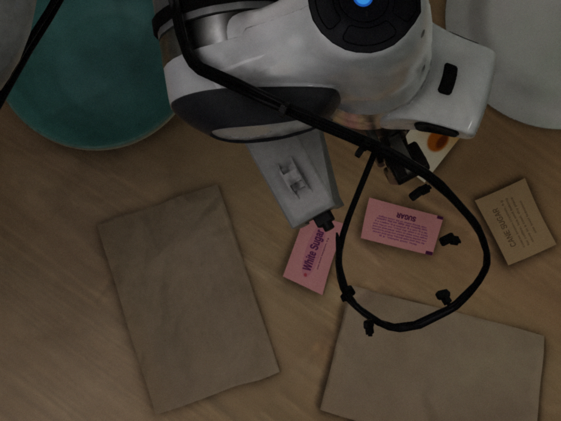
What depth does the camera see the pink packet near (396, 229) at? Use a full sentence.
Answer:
In this image, the depth of the pink packet near (396, 229) is roughly 1.68 meters.
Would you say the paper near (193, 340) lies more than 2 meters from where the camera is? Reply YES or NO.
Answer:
NO
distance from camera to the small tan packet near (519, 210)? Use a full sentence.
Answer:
The small tan packet near (519, 210) is at a depth of 1.67 meters.
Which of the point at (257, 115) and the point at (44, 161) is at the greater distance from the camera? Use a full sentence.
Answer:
For the point at (257, 115) versus the point at (44, 161), the deeper object is the point at (44, 161).
